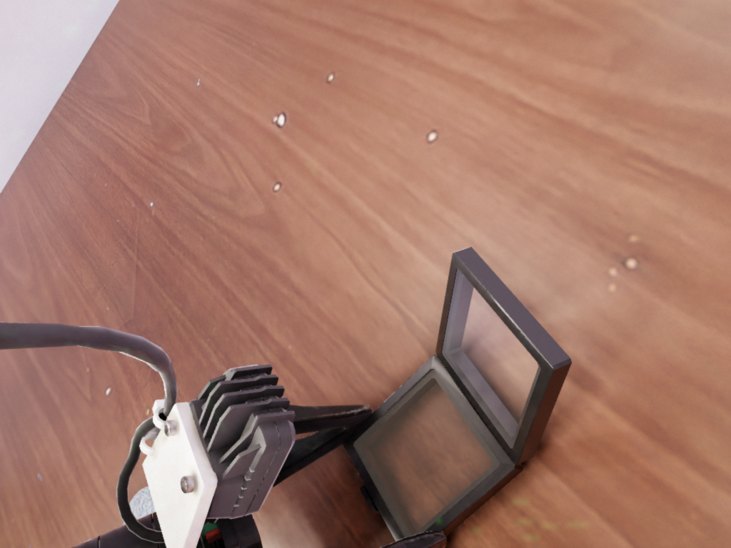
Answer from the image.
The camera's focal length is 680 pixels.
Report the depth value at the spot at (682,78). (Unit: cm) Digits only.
31.3
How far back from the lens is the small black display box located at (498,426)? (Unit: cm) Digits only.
29.5
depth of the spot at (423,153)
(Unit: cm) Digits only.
39.3
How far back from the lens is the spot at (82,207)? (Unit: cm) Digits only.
62.3
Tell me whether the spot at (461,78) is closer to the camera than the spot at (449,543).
No.
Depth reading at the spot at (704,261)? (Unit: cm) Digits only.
28.1
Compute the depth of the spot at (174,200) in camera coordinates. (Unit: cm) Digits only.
53.4
